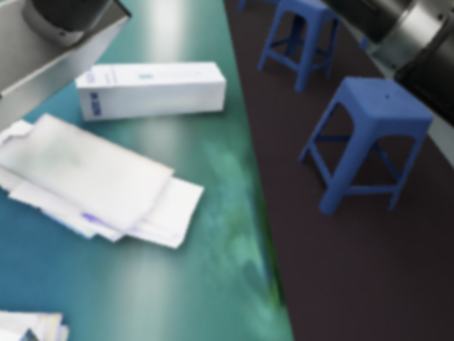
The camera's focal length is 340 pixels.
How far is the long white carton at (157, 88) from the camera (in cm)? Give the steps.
Physical size ~ 17.4 cm
Endpoints: (78, 94), (225, 83)
Apparent size = sqrt((225 - 78)**2 + (94 - 83)**2) = 147 px
Distance from the camera = focal length * physical size / apparent size = 340 * 17.4 / 147 = 40.2 cm
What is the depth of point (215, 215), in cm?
34.9
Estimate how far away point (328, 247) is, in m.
1.290
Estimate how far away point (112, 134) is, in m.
0.403
